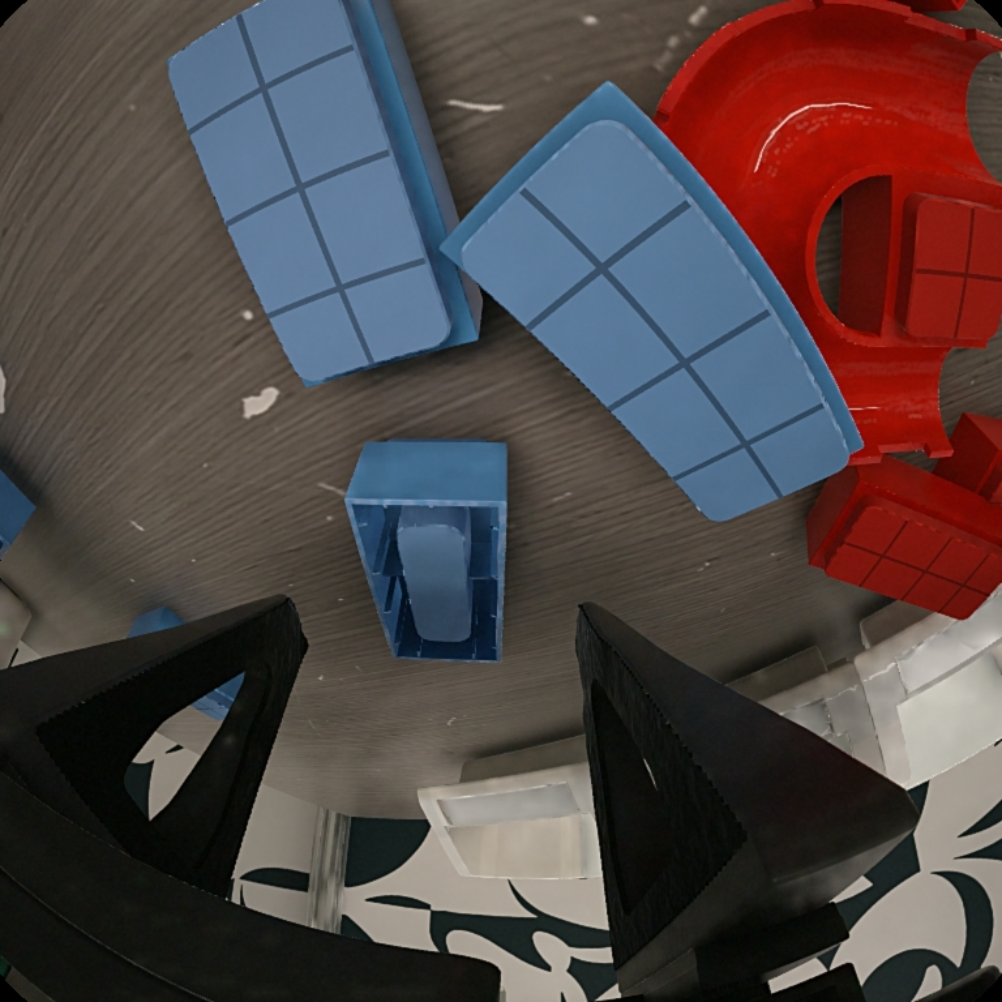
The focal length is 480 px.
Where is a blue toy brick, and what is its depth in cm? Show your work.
Location: (409, 519)
Opposite edges: (359, 550), (504, 550)
Size in pixels = 504 − 359 = 145 px
Actual size ≈ 3.2 cm
Depth = focal length × actual size ÷ size in pixels = 480 × 3.2 ÷ 145 = 10.6 cm
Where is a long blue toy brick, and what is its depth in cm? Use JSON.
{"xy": [330, 227], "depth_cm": 5.4}
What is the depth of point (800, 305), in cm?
7.2
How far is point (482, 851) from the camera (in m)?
0.242
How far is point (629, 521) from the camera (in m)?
0.127
